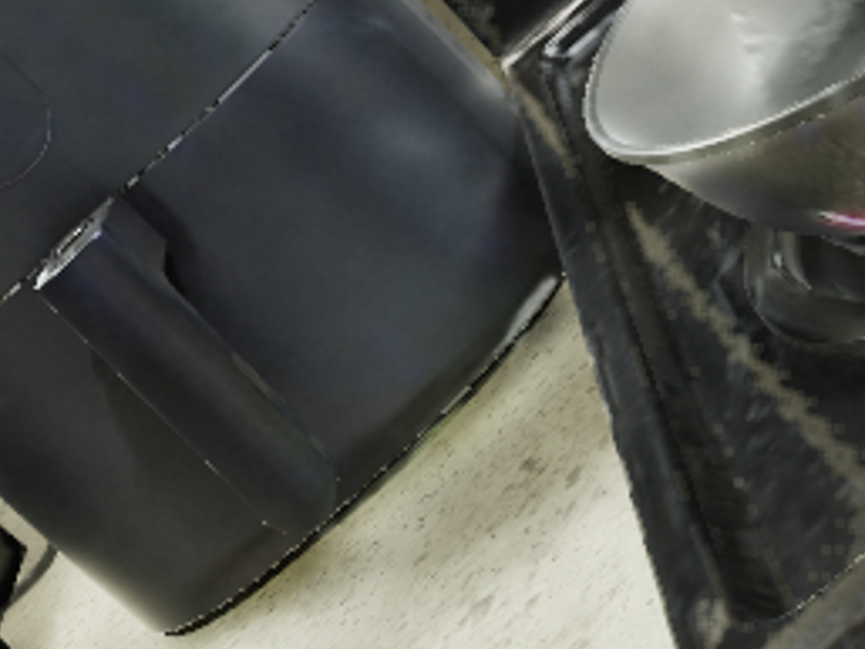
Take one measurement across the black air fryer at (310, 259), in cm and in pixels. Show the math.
True size ≈ 25.5 cm
Edges: (34, 529), (487, 86)
Size in the image = √((487 − 34)² + (529 − 86)²) = 634 px
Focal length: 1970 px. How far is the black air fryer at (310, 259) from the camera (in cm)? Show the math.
Distance from the camera = focal length × true size ÷ size in the image = 1970 × 25.5 ÷ 634 = 79.2 cm
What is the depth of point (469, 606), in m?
0.651
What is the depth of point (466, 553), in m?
0.687
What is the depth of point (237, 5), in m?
0.729
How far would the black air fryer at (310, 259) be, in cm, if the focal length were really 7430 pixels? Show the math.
Distance from the camera = focal length × true size ÷ size in the image = 7430 × 25.5 ÷ 634 = 298.8 cm
